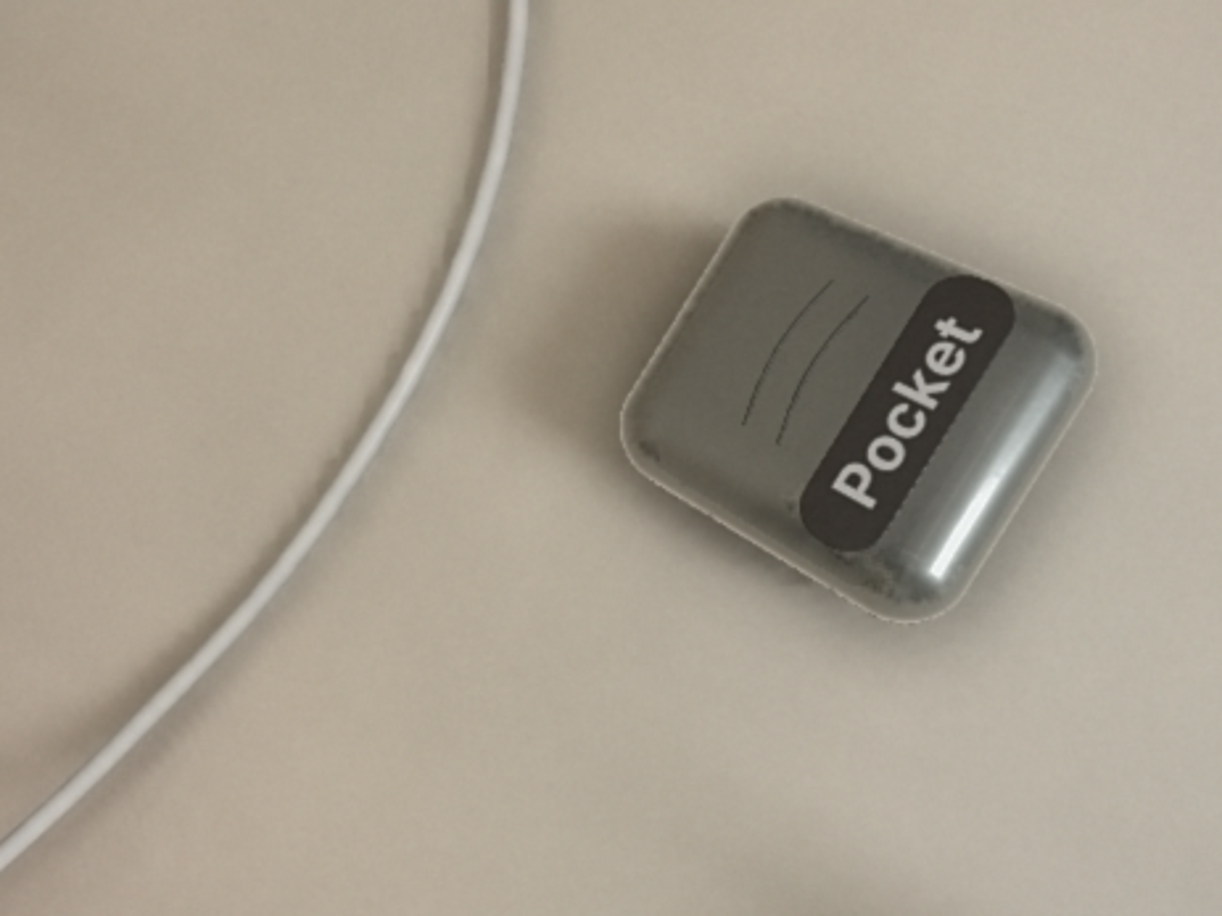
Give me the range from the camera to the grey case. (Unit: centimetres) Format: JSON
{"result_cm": 7.6}
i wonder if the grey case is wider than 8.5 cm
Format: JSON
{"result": false}
